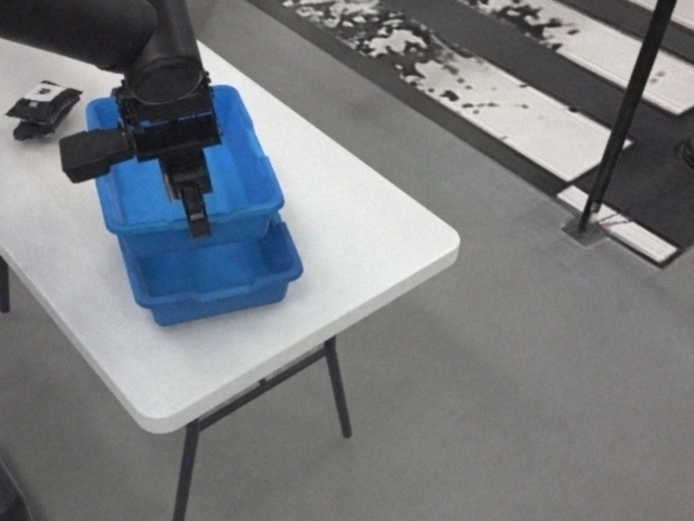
> What is the Euclidean distance between the black packet at pixel x=54, y=98 and the surface at x=347, y=493? I need it in centimeters.
105.0 centimeters.
> Depth of the black packet at pixel x=54, y=98 from the viewer? I need it in centimeters.
136.1 centimeters.
> By what amount is the surface at x=461, y=264 deeper than the surface at x=347, y=493? I need it in centimeters.
57.8 centimeters.
> Tell me the distance between the camera and the surface at x=144, y=84. I need it in centimeters.
68.9 centimeters.
